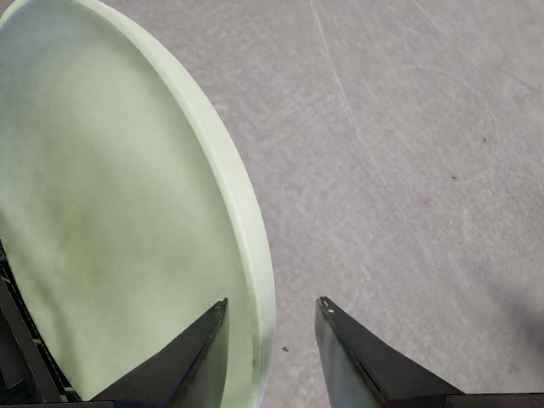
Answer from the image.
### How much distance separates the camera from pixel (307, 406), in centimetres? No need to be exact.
26

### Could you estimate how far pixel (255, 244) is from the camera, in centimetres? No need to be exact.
11

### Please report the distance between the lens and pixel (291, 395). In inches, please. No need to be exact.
10

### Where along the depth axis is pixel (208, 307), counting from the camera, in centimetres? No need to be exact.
17

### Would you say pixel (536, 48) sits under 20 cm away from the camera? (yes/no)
no

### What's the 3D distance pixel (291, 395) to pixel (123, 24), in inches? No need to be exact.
9

